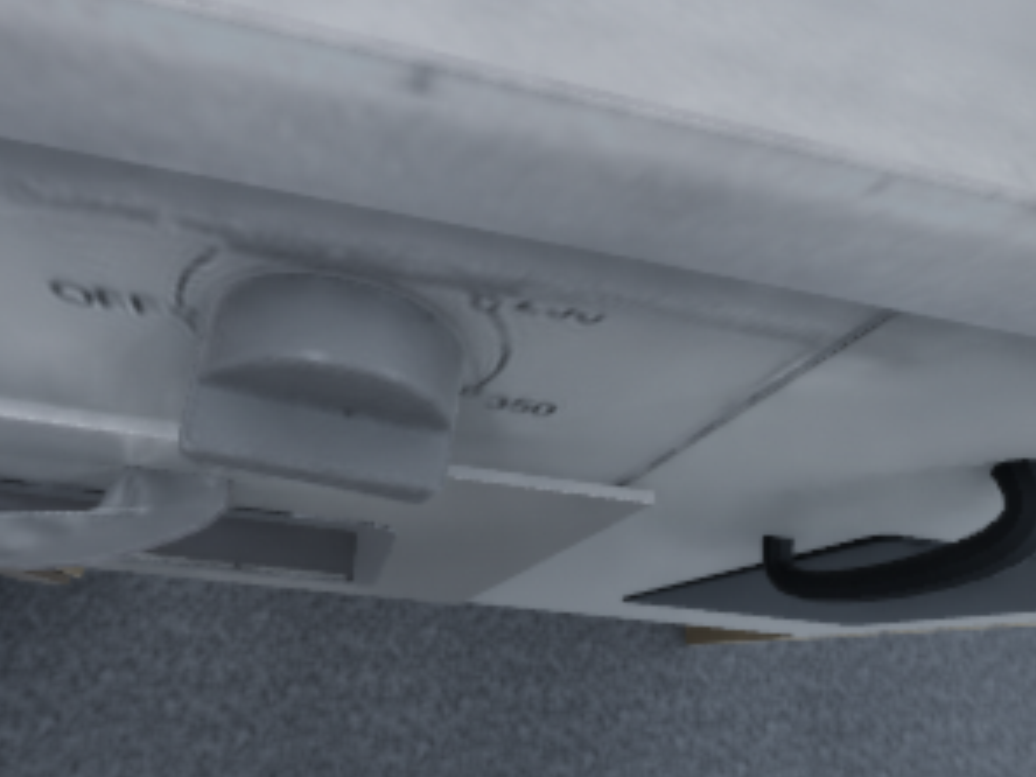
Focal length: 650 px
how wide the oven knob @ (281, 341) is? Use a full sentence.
Edge to edge, the oven knob @ (281, 341) spans 3.6 cm.

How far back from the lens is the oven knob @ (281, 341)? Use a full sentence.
Looking through the camera, the oven knob @ (281, 341) is about 8.2 cm away.

